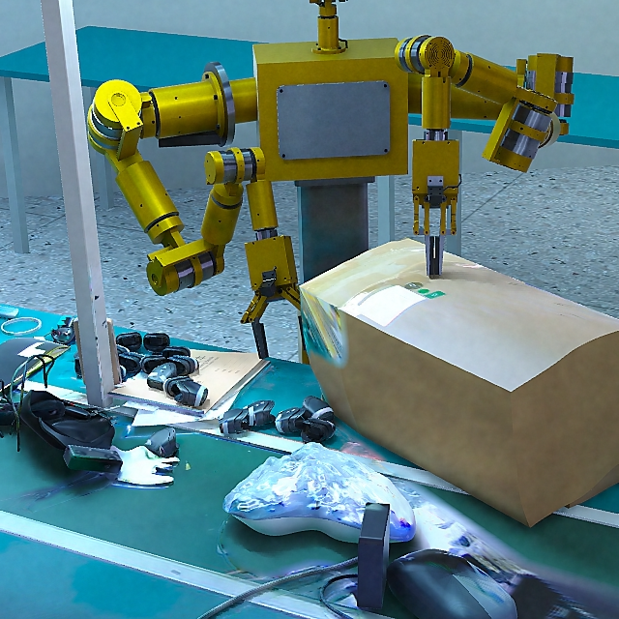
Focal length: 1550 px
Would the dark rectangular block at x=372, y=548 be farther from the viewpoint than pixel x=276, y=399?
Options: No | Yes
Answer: No
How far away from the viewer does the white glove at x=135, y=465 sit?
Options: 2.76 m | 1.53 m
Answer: 2.76 m
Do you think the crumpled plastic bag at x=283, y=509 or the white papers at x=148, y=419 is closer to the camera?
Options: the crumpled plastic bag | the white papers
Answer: the crumpled plastic bag
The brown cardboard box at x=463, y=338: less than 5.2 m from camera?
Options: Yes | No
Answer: Yes
